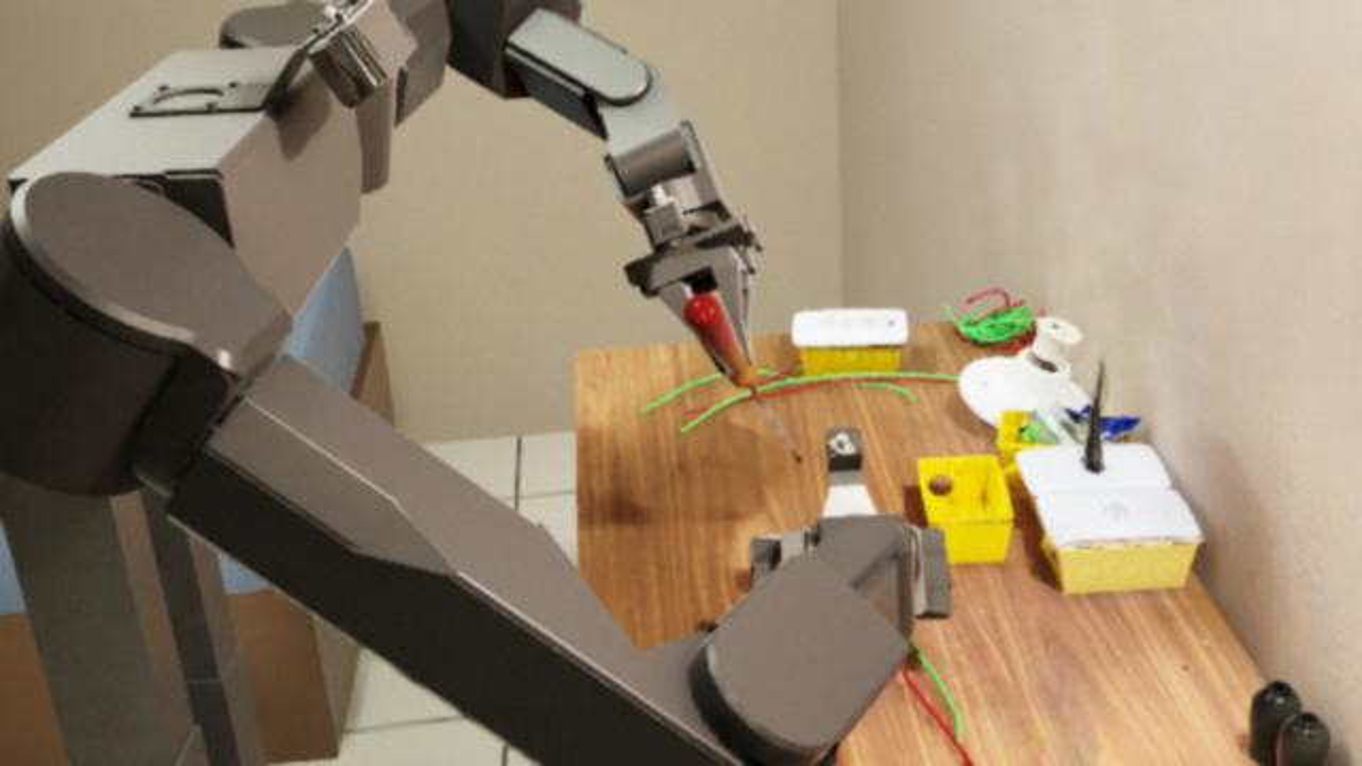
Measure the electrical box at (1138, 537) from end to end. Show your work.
Physical size ≈ 13.3 cm
Opposite edges: (1040, 544), (1202, 534)
Size in pixels = √((1202 - 1040)² + (544 - 534)²) = 162 px
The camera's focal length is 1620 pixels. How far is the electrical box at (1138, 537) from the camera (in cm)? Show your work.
Depth = focal length · physical size / size in pixels = 1620 · 13.3 / 162 = 133.0 cm
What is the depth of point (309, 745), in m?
2.492
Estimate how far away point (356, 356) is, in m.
3.100
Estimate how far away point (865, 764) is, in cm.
114.3
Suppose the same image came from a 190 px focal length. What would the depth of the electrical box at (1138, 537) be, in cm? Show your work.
Depth = focal length · physical size / size in pixels = 190 · 13.3 / 162 = 15.6 cm
